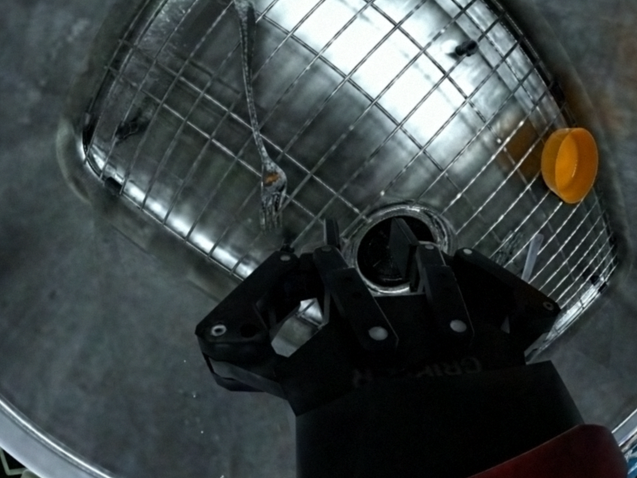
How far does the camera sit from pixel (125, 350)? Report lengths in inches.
6 inches
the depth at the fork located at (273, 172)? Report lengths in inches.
8 inches
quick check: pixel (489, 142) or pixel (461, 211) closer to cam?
Pixel (489, 142)
